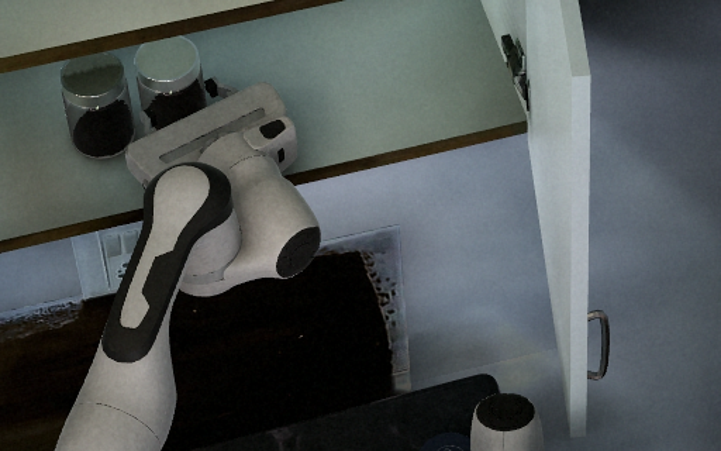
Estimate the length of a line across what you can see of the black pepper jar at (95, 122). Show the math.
Actual size ≈ 8.0 cm
Edge pixels: (69, 129), (133, 114)
Apparent size = √((133 − 69)² + (129 − 114)²) = 66 px
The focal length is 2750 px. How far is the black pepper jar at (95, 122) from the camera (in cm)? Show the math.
Depth = focal length × actual size / apparent size = 2750 × 8.0 / 66 = 333.3 cm
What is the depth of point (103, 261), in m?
3.826
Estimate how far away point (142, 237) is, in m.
3.091
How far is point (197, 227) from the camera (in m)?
3.087
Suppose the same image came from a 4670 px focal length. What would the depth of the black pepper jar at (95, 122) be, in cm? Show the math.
Depth = focal length × actual size / apparent size = 4670 × 8.0 / 66 = 566.1 cm
